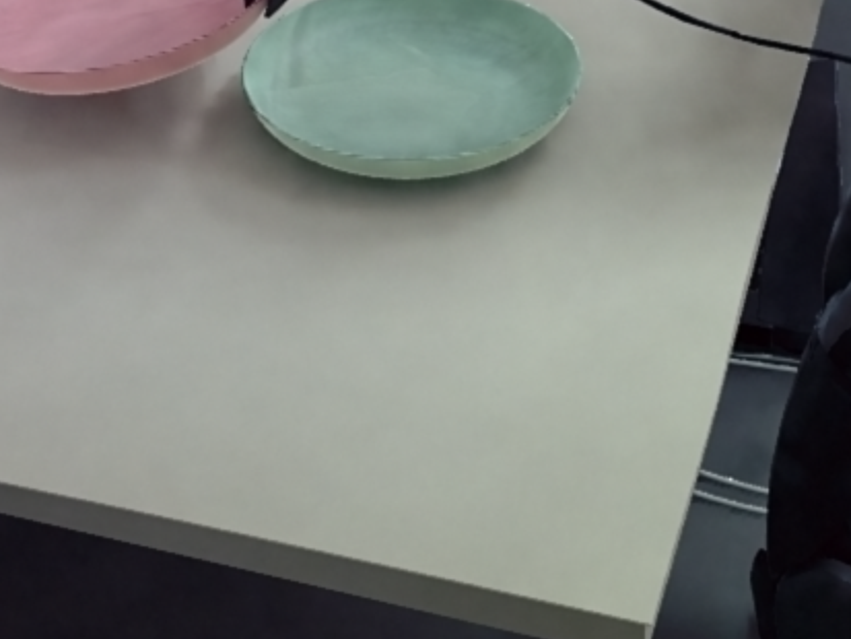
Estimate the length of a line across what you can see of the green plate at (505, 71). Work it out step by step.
Real size: about 19.1 cm
Opposite edges: (241, 80), (581, 80)
Size in pixels = 581 - 241 = 340 px
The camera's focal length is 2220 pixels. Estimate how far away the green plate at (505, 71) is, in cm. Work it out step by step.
Distance = focal length * real size / size in pixels = 2220 * 19.1 / 340 = 124.7 cm
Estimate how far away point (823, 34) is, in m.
2.841
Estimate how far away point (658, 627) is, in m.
1.972
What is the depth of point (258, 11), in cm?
123.8
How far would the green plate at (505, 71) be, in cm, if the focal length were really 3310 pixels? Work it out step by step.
Distance = focal length * real size / size in pixels = 3310 * 19.1 / 340 = 185.9 cm
